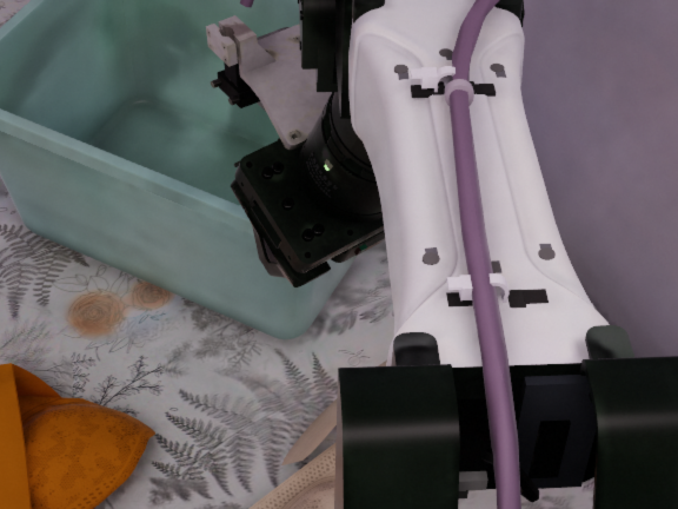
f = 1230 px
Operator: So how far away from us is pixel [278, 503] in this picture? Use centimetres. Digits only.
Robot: 79.0
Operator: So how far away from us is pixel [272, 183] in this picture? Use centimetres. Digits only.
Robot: 61.7
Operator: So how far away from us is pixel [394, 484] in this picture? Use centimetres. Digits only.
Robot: 30.3
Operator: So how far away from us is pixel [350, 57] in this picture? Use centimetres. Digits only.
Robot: 45.6
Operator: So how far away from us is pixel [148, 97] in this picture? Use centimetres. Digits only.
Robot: 102.7
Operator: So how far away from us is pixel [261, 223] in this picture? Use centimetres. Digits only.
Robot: 62.8
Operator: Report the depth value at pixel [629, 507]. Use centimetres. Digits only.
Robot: 30.9
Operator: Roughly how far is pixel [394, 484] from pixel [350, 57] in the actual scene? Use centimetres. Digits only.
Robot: 20.0
